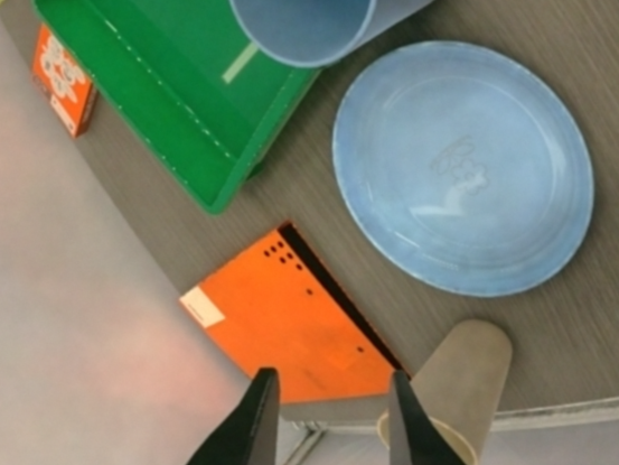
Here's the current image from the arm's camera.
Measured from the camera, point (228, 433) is 0.12 metres away.
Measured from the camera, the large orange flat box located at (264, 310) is 0.58 metres away.
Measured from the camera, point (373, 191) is 0.39 metres away.
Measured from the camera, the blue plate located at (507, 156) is 0.31 metres away.
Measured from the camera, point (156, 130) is 0.46 metres away.
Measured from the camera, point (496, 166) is 0.32 metres away.
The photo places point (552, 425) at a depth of 0.46 metres.
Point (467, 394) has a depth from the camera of 0.33 metres.
